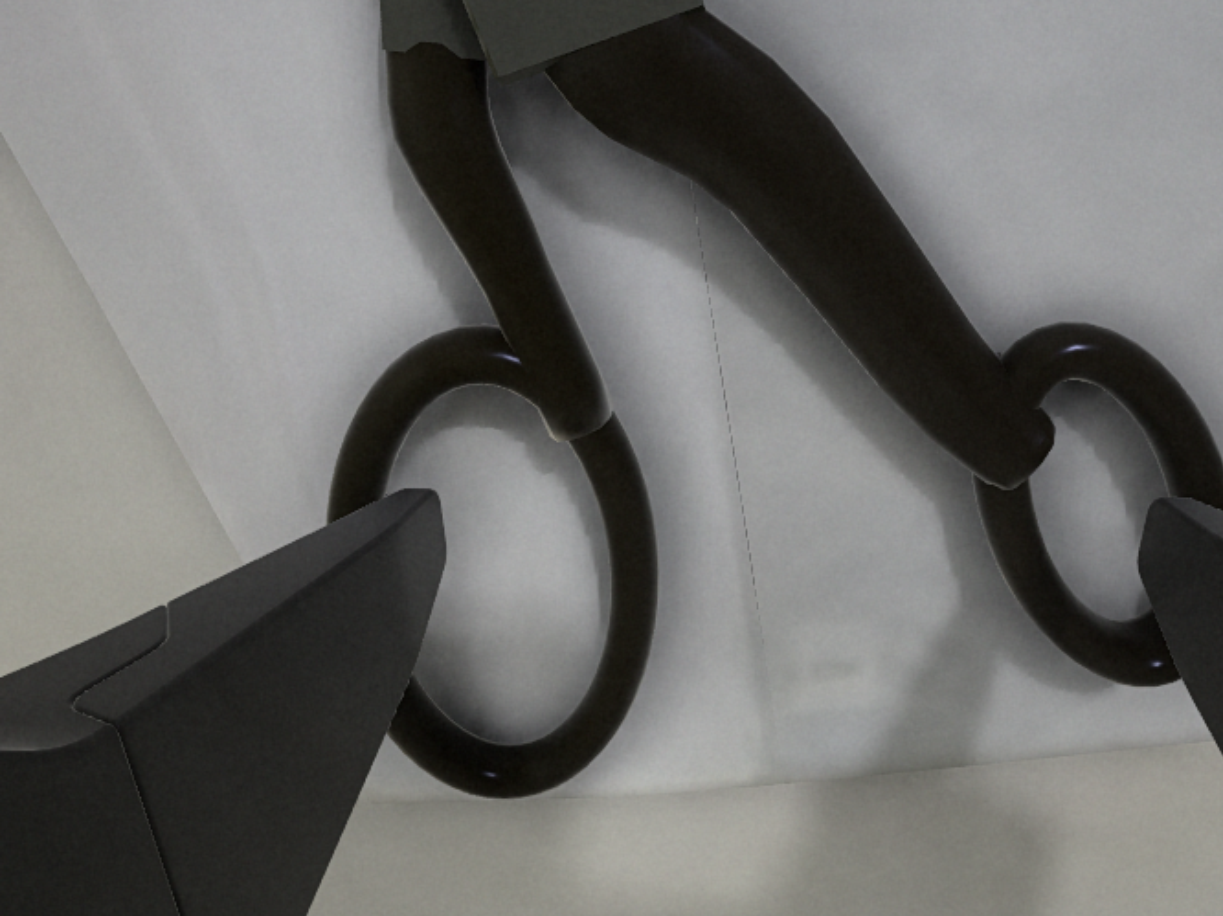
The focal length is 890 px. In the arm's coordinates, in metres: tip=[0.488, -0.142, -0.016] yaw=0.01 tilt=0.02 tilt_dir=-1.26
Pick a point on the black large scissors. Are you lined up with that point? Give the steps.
Black large scissors: at (619, 35)
Going straight down, the gripper lands at: (779, 449)
Error right in the picture ≈ -0.019 m
Error up in the picture ≈ 0.057 m
Picture right, in the arm's axes = (cos(yaw), sin(yaw)) = (cos(0.01), sin(0.01)) = (1.000, 0.010)
Picture up, in the arm's axes = (-sin(yaw), cos(yaw)) = (-0.010, 1.000)
Move = error right × picture right + error up × picture up = -0.019 × (1.000, 0.010) + 0.057 × (-0.010, 1.000) = (-0.020, 0.057) m
Goal = tip + move = (0.488, -0.142) + (-0.020, 0.057) = (0.468, -0.085) m
Distance to move = √((-0.020)² + 0.057²) = 0.060 m
Lined up (within 0.02 m)? 0.060 ≥ 0.02, so no
